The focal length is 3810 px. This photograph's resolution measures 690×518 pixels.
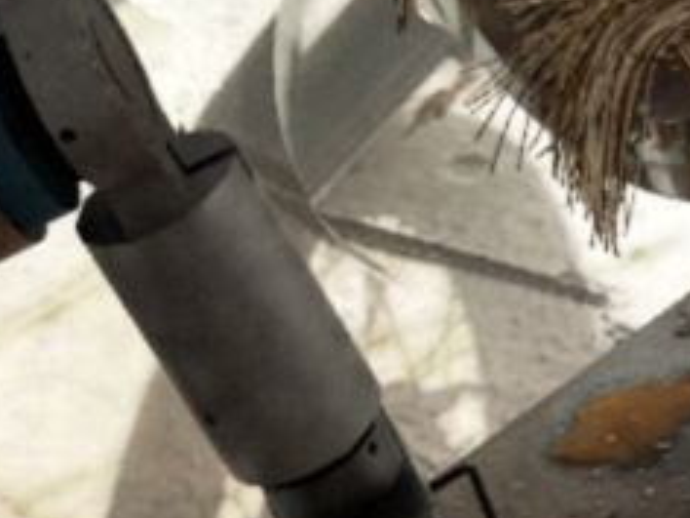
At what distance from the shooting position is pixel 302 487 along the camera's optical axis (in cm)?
100.4

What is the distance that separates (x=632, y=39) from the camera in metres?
1.228

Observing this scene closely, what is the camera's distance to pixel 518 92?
51.99 inches

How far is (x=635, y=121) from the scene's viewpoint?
1.280 meters

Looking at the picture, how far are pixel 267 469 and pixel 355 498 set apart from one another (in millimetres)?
27

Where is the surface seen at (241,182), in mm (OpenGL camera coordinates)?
(-26, 19, -969)

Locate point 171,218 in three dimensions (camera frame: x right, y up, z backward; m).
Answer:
(-0.044, 0.010, -0.959)

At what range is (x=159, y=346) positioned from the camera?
98.3 cm

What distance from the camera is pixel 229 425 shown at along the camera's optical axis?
99.1 centimetres

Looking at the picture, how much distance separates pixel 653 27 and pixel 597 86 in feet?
0.087

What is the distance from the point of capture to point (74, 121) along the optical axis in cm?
93.4

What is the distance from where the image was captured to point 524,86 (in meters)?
1.316

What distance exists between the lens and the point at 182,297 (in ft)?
3.173

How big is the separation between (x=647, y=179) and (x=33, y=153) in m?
0.382

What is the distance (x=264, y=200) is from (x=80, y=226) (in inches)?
1.89

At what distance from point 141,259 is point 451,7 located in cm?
38.2

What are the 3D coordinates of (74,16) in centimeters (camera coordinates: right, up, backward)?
(-6.6, 6.0, -93.5)

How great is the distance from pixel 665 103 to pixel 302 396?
328mm
